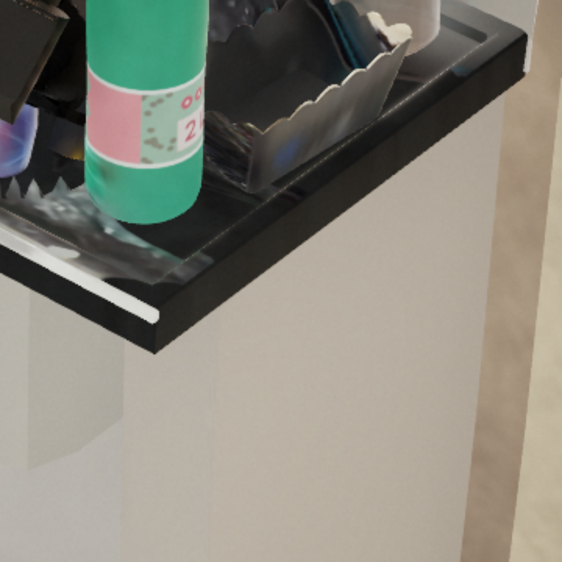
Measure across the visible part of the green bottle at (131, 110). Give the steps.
Actual size ≈ 8.5 cm
Edge pixels: (85, 110), (202, 111)
Size in the image = √((202 − 85)² + (111 − 110)²) = 117 px
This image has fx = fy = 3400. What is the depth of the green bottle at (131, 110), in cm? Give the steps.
Depth = focal length × actual size / size in the image = 3400 × 8.5 / 117 = 247.0 cm
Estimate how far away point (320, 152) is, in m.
2.590
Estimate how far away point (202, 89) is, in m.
2.467
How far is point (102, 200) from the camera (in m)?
2.504
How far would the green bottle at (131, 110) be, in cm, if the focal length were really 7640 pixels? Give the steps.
Depth = focal length × actual size / size in the image = 7640 × 8.5 / 117 = 555.0 cm
